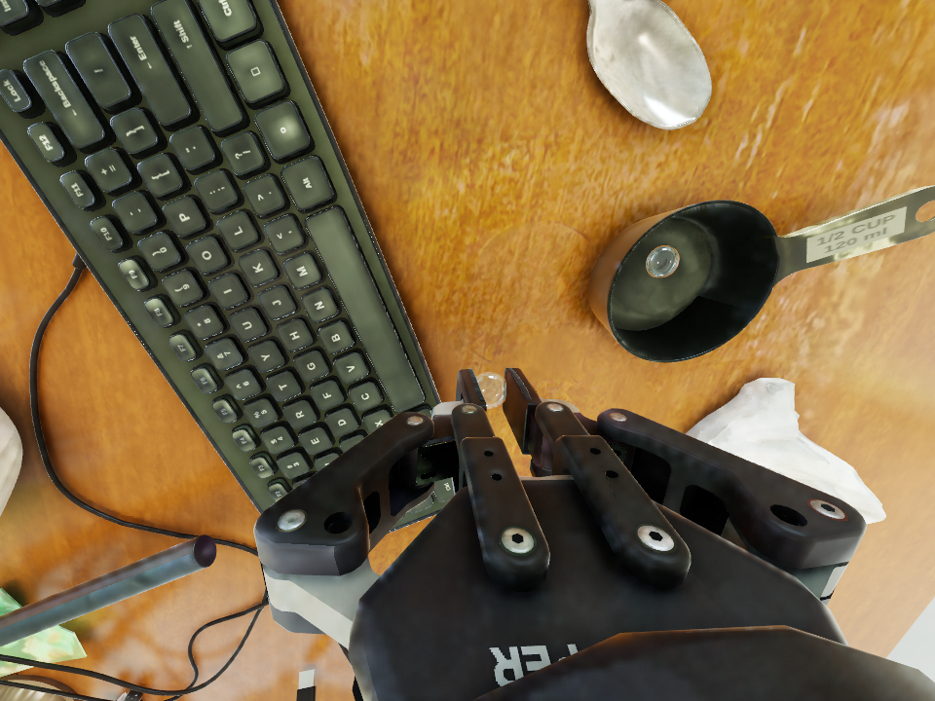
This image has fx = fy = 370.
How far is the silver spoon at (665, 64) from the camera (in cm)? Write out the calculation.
True span ≈ 5.1 cm
Opposite edges: (592, 64), (706, 64)
Apparent span = 706 - 592 = 114 px
Depth = focal length × true span / apparent span = 370 × 5.1 / 114 = 16.6 cm
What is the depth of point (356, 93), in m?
0.182
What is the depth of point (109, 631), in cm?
29.4
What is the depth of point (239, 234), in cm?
18.0
